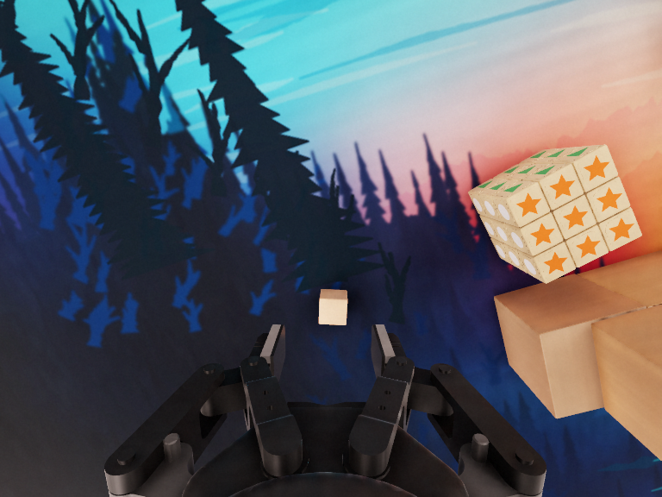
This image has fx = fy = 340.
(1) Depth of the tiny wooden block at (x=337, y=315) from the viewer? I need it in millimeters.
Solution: 237 mm.
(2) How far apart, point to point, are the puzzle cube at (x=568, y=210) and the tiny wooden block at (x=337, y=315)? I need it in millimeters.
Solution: 151 mm.
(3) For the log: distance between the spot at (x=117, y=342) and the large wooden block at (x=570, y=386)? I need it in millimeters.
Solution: 320 mm.
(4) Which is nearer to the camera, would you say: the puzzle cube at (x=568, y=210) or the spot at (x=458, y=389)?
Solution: The spot at (x=458, y=389).
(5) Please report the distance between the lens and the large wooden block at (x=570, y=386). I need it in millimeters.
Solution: 201 mm.
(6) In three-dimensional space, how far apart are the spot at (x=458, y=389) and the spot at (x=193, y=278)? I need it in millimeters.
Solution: 197 mm.
